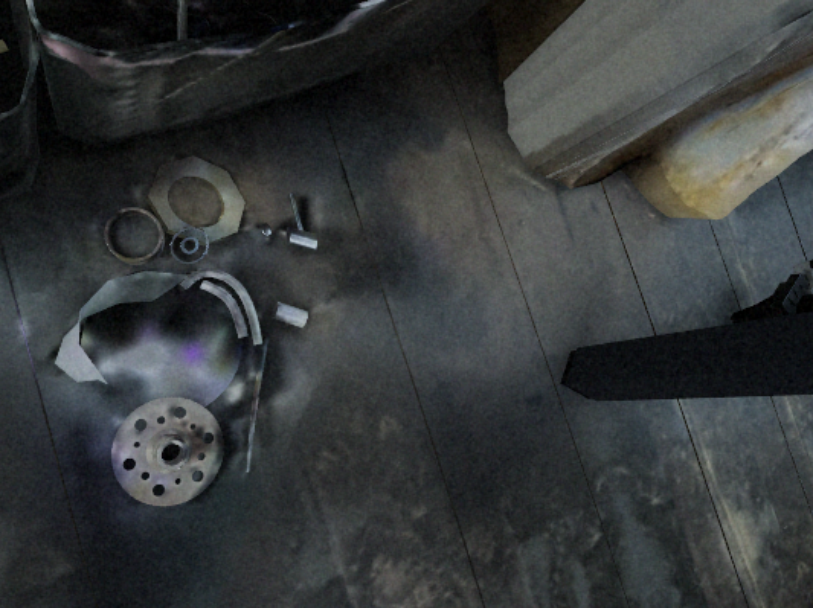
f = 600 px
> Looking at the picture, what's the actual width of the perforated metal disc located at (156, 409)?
roughly 101 millimeters
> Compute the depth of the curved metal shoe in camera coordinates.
Maybe 616 millimeters.
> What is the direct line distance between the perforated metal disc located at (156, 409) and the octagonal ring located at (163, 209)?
Best guess: 197 millimeters.
